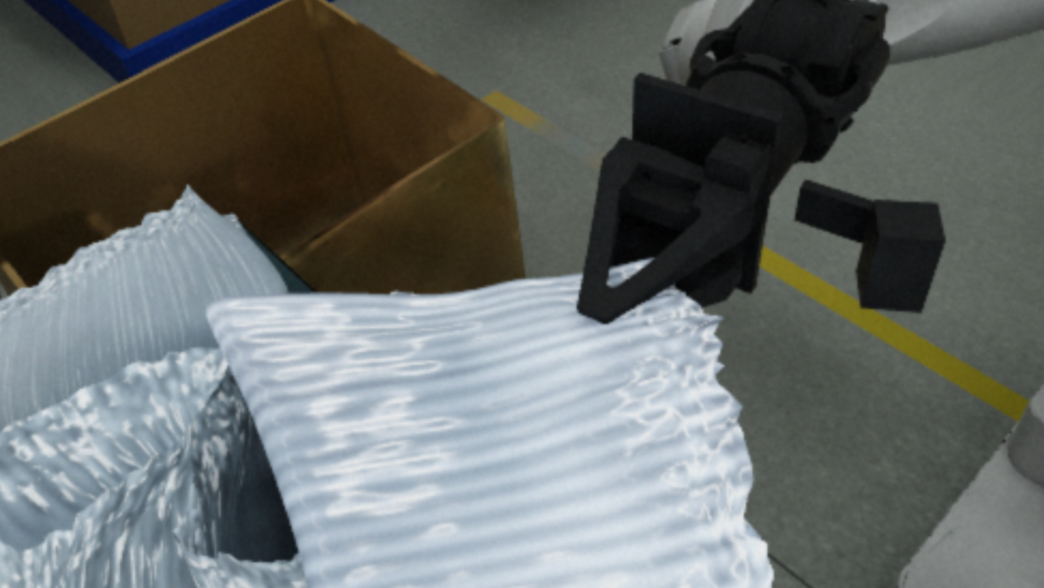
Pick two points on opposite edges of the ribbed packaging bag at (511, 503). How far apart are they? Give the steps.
Real span ≈ 15.6 cm
Opposite edges: (294, 532), (752, 473)
Apparent span = √((752 − 294)² + (532 − 473)²) = 462 px
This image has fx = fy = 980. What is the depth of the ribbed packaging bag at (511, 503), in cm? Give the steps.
Distance = focal length × real span / apparent span = 980 × 15.6 / 462 = 33.1 cm
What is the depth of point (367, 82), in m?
1.461
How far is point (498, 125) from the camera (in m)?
1.185
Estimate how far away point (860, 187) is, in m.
2.074
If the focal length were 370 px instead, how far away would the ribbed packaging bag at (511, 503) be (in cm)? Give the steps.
Distance = focal length × real span / apparent span = 370 × 15.6 / 462 = 12.5 cm
